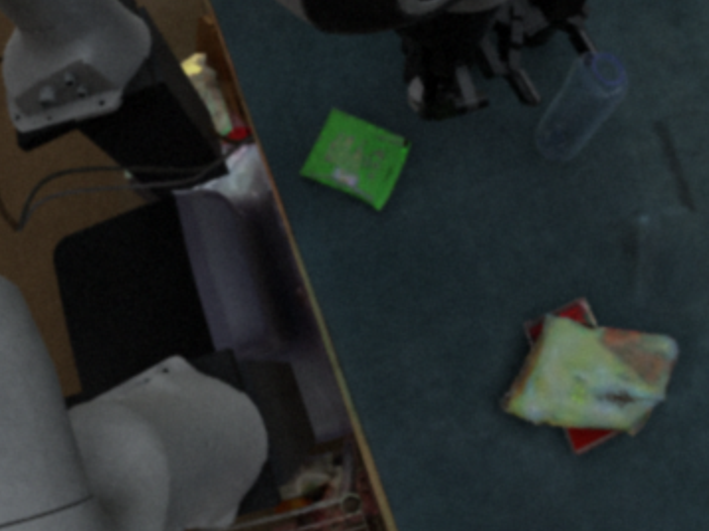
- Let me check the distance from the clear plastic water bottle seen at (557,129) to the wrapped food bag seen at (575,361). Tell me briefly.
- Looks like 9.0in.
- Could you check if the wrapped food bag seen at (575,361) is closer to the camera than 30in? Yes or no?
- yes
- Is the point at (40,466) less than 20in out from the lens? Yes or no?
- yes
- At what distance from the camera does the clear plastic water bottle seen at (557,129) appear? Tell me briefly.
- Looks like 20.0in.
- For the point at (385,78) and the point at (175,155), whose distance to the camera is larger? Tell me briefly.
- The more distant is the point at (175,155).
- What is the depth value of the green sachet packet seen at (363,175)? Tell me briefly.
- Approximately 22.6in.
